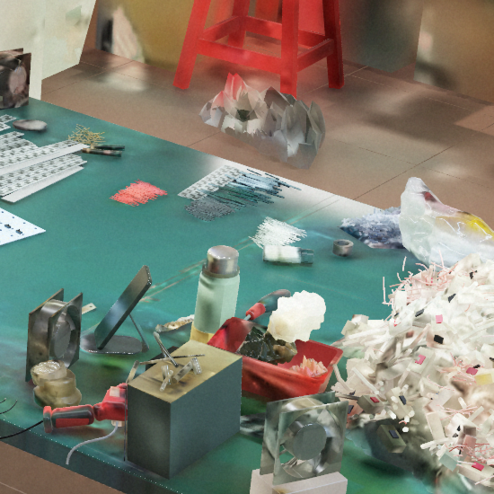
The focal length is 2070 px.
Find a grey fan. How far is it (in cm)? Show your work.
Location: (317, 417)
Edges: (299, 480), (308, 395)
Span in the image = √((308 − 299)² + (480 − 395)²) = 85 px
Actual span ≈ 12.8 cm
Depth = focal length × actual span / span in the image = 2070 × 12.8 / 85 = 311.7 cm
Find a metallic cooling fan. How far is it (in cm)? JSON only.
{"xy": [64, 321], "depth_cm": 338.2}
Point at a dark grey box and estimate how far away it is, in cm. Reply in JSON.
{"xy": [183, 398], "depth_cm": 309.3}
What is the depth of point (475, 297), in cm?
327.9
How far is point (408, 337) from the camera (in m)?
3.348
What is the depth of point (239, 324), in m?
3.499
